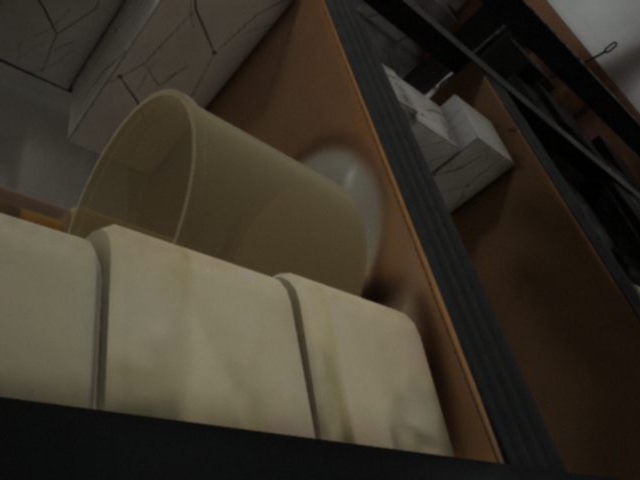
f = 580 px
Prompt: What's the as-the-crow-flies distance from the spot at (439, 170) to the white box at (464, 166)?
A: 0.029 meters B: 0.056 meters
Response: A: 0.029 meters

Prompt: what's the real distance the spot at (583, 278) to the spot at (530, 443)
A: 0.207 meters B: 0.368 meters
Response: B: 0.368 meters

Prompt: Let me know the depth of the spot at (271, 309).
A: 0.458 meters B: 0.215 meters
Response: B: 0.215 meters

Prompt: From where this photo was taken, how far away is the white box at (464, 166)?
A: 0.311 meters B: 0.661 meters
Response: B: 0.661 meters

